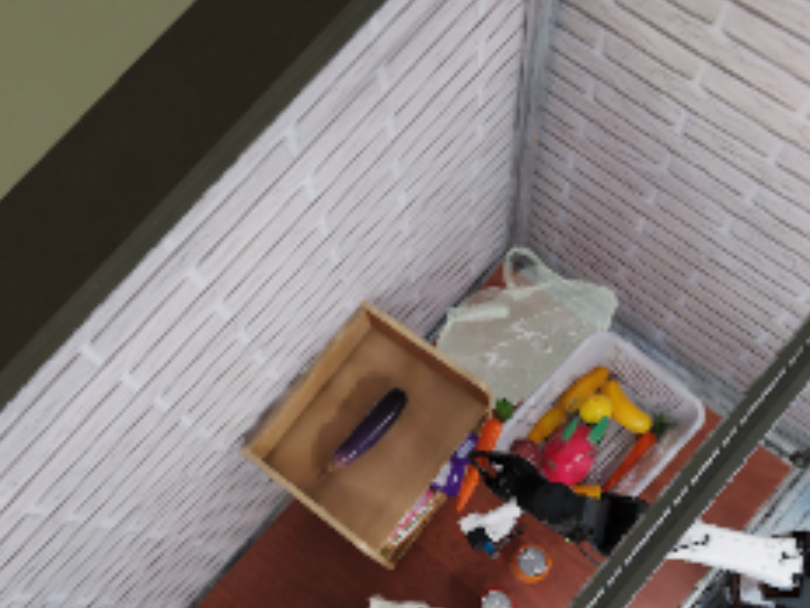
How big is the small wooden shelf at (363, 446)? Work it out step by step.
Physical size ≈ 32.4 cm
Edge pixels: (314, 513), (437, 349)
Size in the image = √((437 - 314)² + (513 - 349)²) = 205 px
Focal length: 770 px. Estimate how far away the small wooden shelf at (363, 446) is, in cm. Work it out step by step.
Distance = focal length · physical size / size in the image = 770 · 32.4 / 205 = 121.7 cm
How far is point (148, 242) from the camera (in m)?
0.747
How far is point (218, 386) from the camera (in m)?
1.051
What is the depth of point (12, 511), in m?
0.853
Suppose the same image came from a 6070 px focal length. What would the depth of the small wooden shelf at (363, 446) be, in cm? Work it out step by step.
Distance = focal length · physical size / size in the image = 6070 · 32.4 / 205 = 959.4 cm
